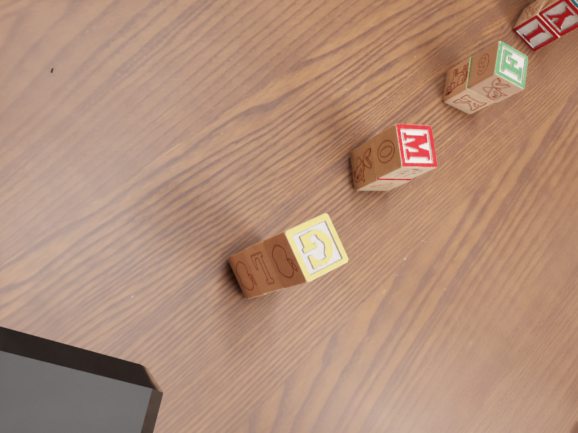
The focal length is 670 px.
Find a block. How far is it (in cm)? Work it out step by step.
Location: (502, 67)
Edges: (472, 58), (524, 86)
Span in the image = sqrt((524 - 472)^2 + (86 - 58)^2) = 59 px
Real span ≈ 4.7 cm
Distance from the camera = focal length * real span / span in the image = 670 * 4.7 / 59 = 53.4 cm
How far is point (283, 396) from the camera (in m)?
0.432
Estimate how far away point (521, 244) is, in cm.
55.2
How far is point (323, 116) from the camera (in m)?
0.492
